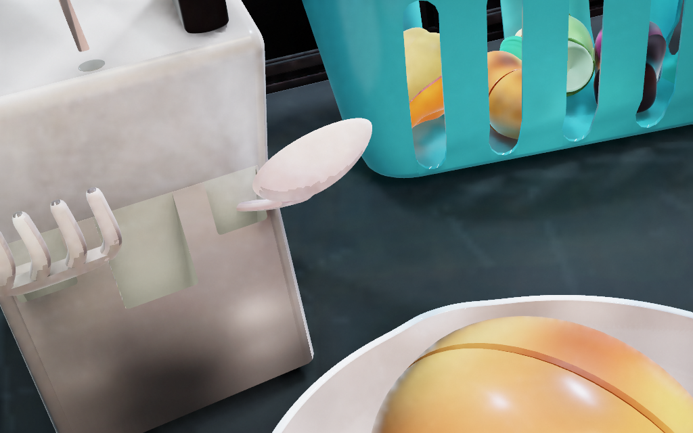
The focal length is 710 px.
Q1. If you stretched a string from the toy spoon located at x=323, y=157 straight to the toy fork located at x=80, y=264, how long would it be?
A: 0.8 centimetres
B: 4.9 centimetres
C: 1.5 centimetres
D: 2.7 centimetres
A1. B

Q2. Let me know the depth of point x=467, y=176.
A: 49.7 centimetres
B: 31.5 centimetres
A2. B

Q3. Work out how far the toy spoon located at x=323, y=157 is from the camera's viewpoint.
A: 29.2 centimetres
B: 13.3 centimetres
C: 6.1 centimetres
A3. B

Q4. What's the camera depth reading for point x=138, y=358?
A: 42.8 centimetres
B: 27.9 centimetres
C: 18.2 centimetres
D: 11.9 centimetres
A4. C

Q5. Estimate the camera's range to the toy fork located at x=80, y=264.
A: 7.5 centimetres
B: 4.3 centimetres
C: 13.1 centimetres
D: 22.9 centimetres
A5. C

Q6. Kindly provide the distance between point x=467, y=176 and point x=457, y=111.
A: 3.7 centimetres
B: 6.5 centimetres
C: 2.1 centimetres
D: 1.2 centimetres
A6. A

